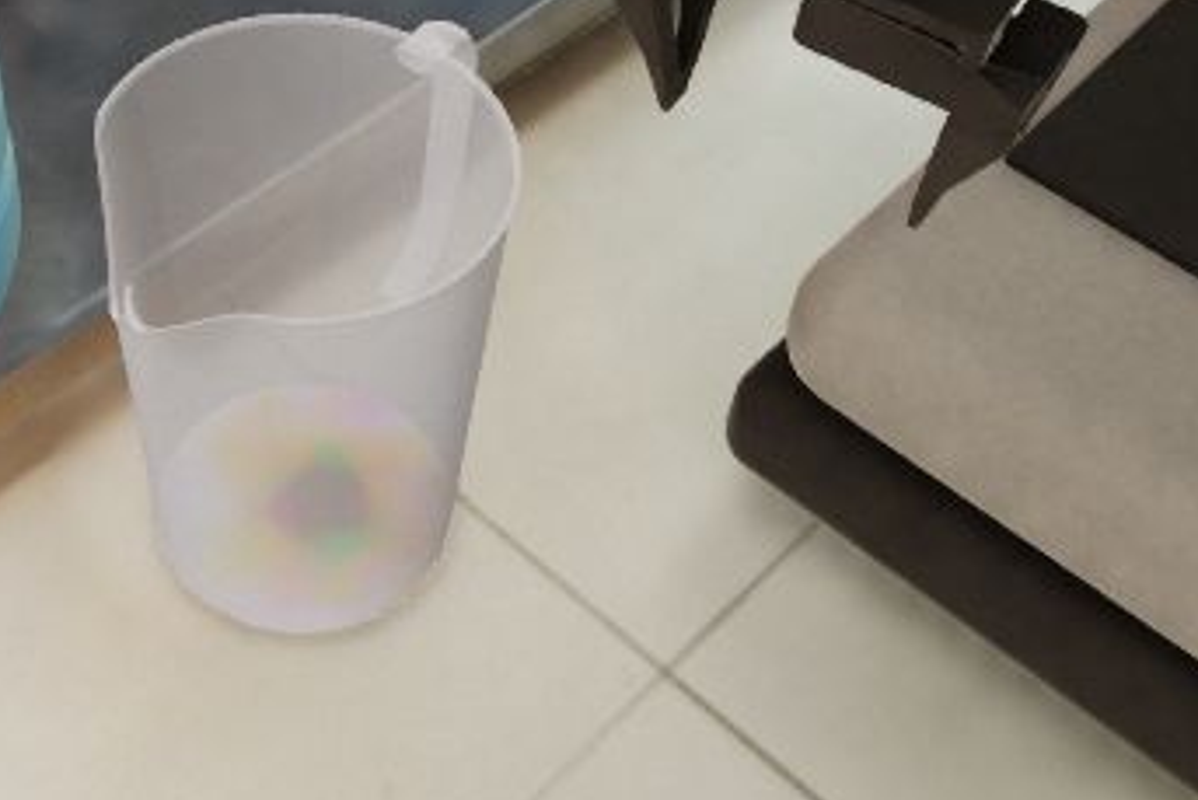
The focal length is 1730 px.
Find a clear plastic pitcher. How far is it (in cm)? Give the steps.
Pixel: (249, 246)
Endpoints: (294, 14), (354, 625)
Apparent span = √((354 − 294)² + (625 − 14)²) = 614 px
True span ≈ 30.5 cm
Distance = focal length × true span ÷ apparent span = 1730 × 30.5 ÷ 614 = 85.9 cm
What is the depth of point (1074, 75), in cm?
90.7
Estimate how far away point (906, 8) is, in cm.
48.0
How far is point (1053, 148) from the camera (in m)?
0.858
